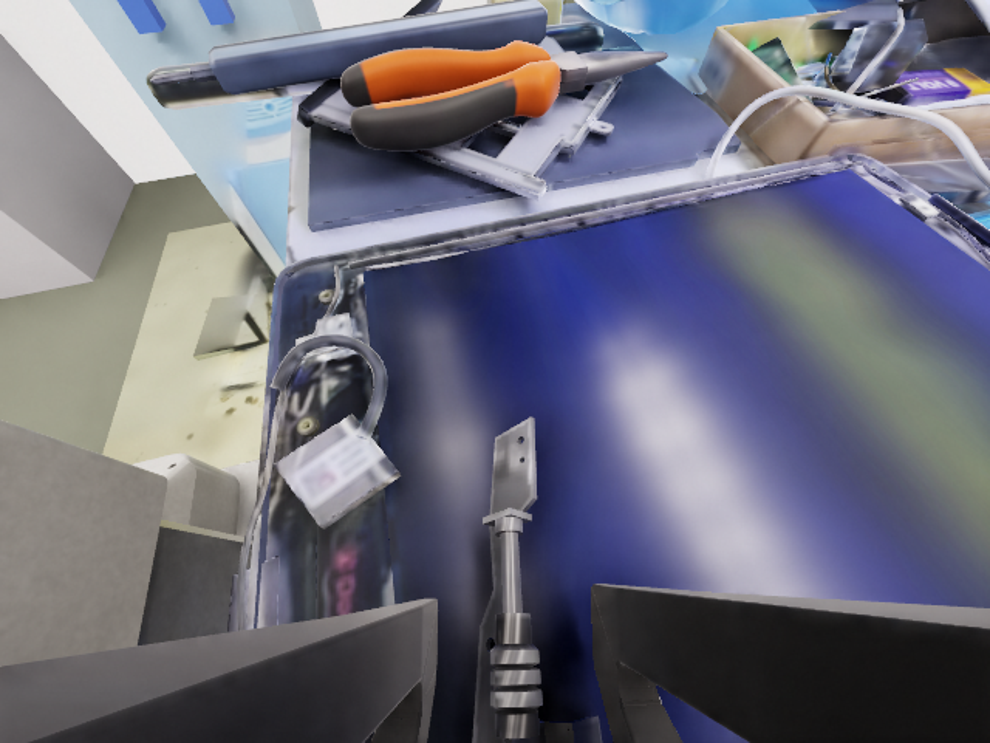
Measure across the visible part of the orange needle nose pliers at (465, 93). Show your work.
Physical size ≈ 13.5 cm
Opposite edges: (351, 106), (617, 76)
Size in pixels = √((617 - 351)² + (106 - 76)²) = 268 px
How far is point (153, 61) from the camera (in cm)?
64.6
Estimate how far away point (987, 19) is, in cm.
17.9
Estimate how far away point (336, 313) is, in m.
0.13
